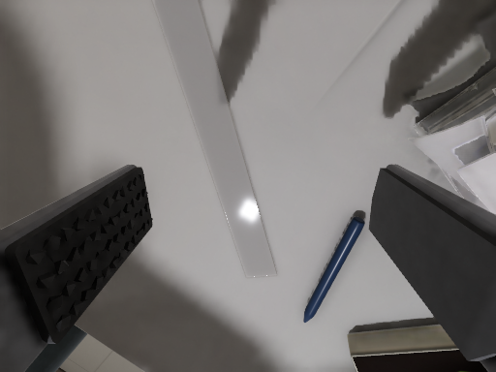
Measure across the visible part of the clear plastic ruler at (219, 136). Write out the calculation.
True span ~ 2.5 cm
Opposite edges: (199, 143), (236, 131)
Span in the image = sqrt((236 - 199)**2 + (143 - 131)**2) = 39 px
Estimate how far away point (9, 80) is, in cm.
16.9
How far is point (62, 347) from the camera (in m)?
0.35
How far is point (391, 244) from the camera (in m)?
0.08
